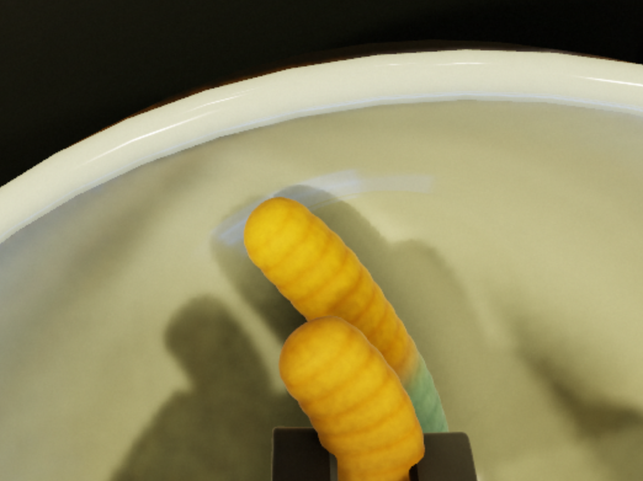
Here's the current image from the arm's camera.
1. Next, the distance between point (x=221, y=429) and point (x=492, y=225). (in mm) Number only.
46
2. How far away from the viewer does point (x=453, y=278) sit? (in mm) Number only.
150
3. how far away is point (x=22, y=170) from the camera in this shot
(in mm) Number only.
148
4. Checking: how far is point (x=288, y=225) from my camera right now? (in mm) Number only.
130
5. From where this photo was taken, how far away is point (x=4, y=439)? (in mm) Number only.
127
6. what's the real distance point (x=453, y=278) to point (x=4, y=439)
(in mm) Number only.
60
